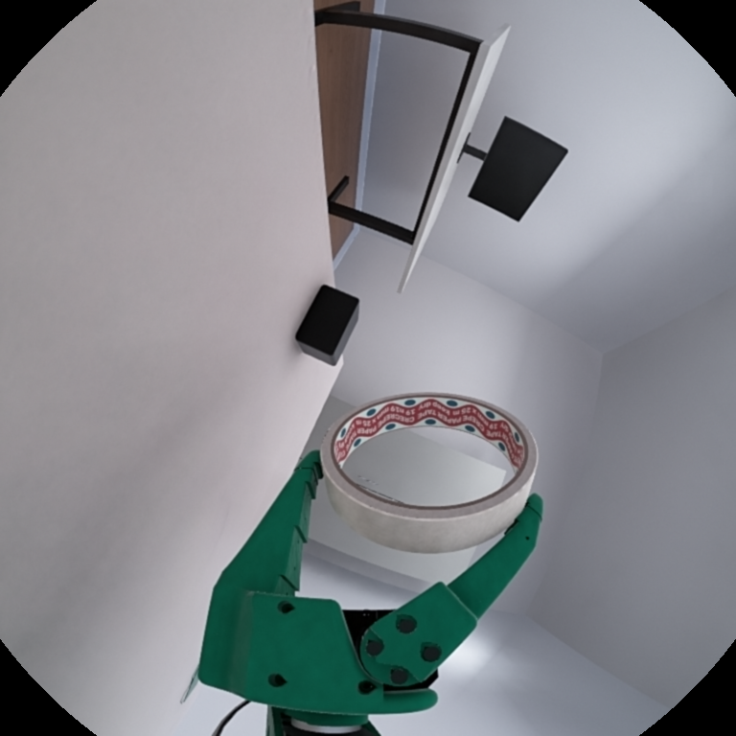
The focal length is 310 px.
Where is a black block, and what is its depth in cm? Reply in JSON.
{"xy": [331, 333], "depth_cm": 20.9}
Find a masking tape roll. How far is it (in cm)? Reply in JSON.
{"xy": [451, 527], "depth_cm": 8.6}
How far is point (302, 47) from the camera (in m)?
0.06
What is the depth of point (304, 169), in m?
0.11
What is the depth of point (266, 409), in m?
0.22
